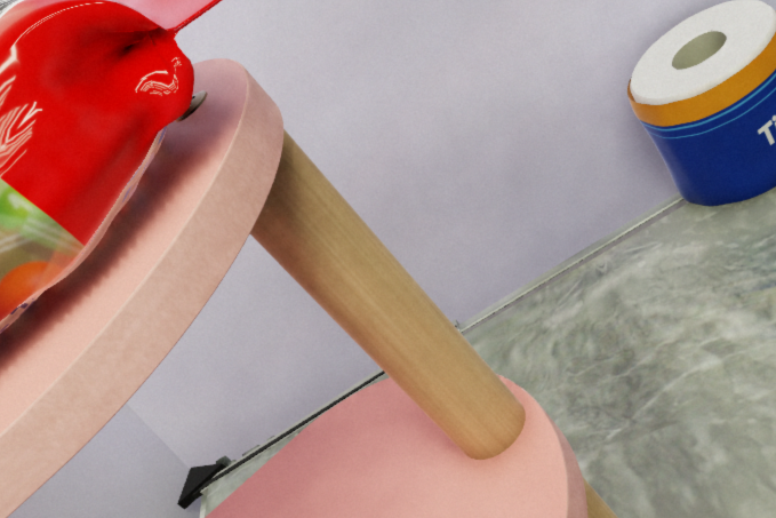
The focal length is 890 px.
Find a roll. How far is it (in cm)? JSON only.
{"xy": [693, 101], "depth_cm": 56.8}
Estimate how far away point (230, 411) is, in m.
0.842
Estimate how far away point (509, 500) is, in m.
0.315
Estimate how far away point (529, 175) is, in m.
0.716
